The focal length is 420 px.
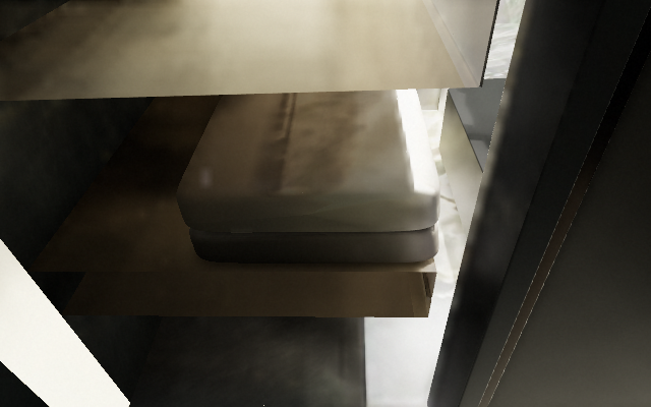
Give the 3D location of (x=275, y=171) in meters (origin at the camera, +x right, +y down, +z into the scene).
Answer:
(-0.061, -0.039, 0.506)

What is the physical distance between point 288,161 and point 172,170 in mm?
310

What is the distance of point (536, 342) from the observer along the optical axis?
0.505 m

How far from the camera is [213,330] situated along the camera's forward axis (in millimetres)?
948

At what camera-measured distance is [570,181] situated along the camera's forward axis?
12.34 inches

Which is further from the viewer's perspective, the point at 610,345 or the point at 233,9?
the point at 233,9

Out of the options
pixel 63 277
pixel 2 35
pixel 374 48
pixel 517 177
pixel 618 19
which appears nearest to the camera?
pixel 618 19

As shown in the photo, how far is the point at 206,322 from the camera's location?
965mm

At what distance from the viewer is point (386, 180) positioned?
48.1 cm

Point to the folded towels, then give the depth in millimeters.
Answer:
(376,252), 535 millimeters

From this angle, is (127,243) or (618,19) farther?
(127,243)

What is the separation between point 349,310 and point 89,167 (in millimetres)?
497

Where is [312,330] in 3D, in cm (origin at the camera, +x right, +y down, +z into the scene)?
(-2.8, 28.2, 93.5)

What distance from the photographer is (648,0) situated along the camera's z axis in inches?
9.09

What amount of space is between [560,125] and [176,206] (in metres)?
0.549

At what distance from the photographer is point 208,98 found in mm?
941

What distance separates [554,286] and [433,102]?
1298 millimetres

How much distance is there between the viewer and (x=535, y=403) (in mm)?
610
